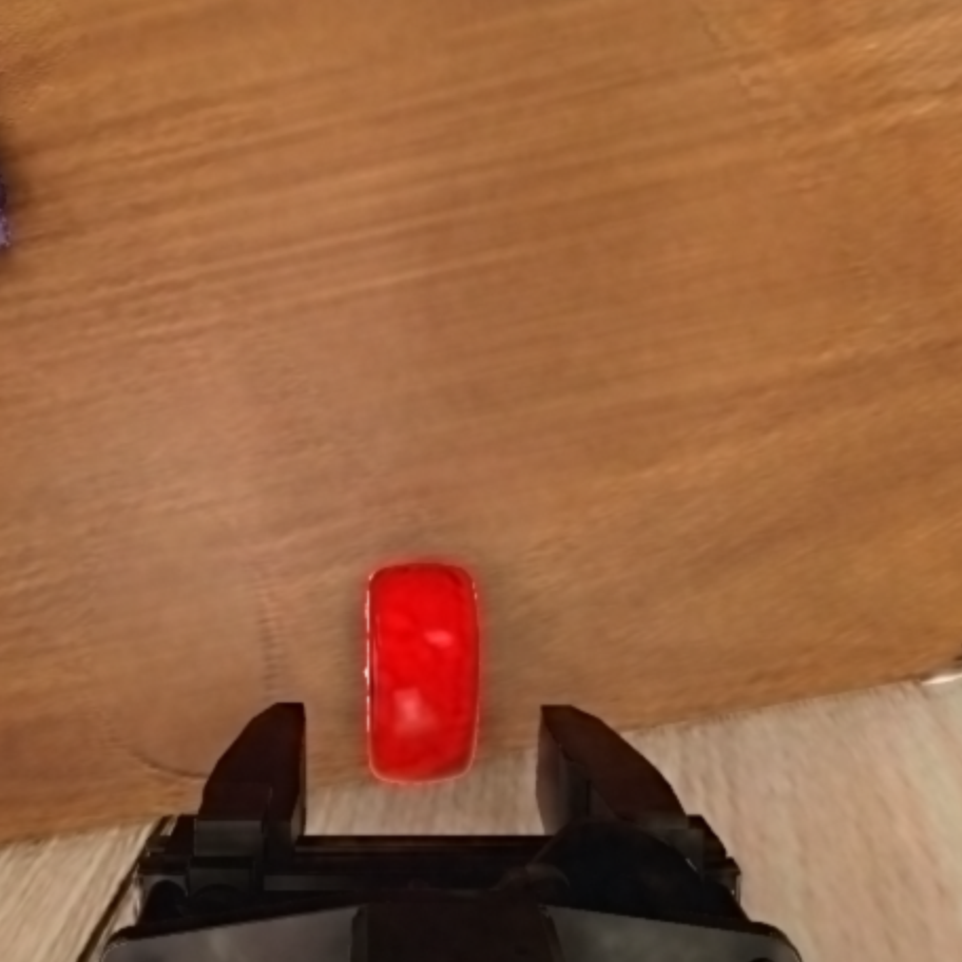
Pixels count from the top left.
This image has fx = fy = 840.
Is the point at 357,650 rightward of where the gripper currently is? no
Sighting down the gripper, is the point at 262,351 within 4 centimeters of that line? no
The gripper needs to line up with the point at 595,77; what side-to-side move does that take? Probably 3.7 centimeters to the right.
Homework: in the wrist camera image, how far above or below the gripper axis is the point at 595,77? You need 14.8 centimeters up.
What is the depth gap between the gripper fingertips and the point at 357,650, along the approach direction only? The point at 357,650: 4.3 centimeters.
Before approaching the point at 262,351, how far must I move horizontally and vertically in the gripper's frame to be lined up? Shift 3.8 centimeters to the left and 8.9 centimeters up.
